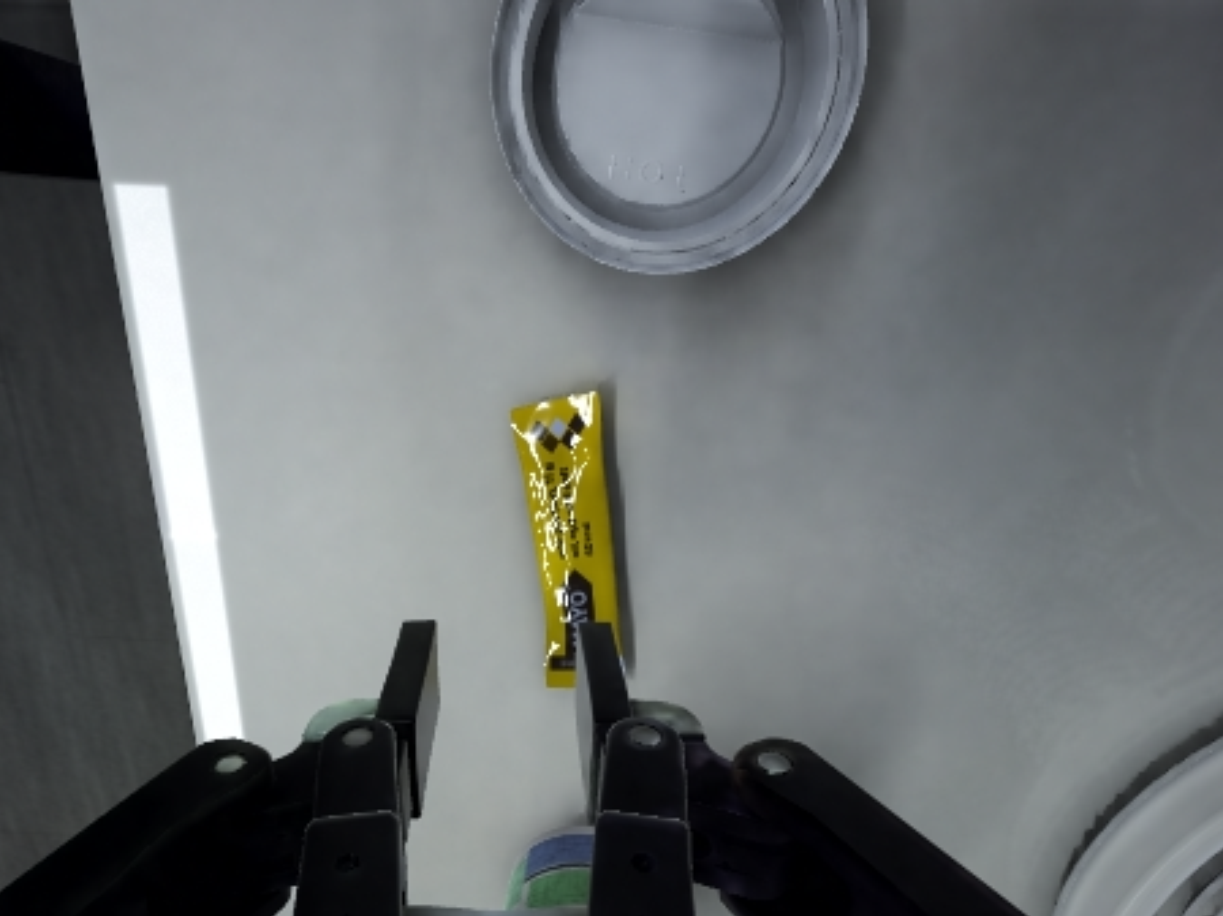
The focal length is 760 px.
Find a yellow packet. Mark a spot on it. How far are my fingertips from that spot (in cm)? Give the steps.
Where the fingertips would meet: pixel (508, 662), depth: about 16.4 cm
Yellow packet: pixel (569, 449), depth: about 24.6 cm
Ahead = object depth - fingertip depth = 24.6 - 16.4 = 8.2 cm
Right of the fingertips: about 1.8 cm
Down from the fingertips: about -5.6 cm
Straight-line distance = sqrt(ahead^2 + right^2 + down^2) = sqrt(8.2^2 + 1.8^2 + (-5.6)^2) = 10.1 cm
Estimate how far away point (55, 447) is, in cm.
117.7
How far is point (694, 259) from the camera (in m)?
0.210
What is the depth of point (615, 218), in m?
0.218
